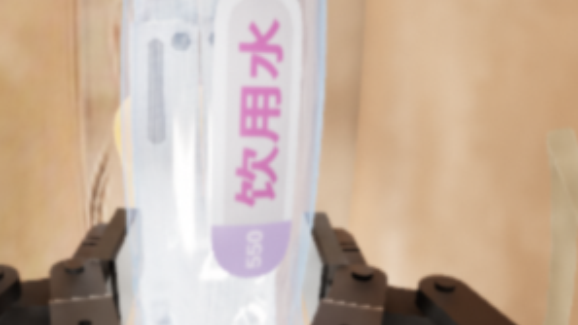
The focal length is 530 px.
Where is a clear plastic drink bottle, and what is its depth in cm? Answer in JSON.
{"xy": [195, 16], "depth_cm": 11.1}
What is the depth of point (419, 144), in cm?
18.6
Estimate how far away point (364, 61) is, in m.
0.270
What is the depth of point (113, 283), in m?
0.121
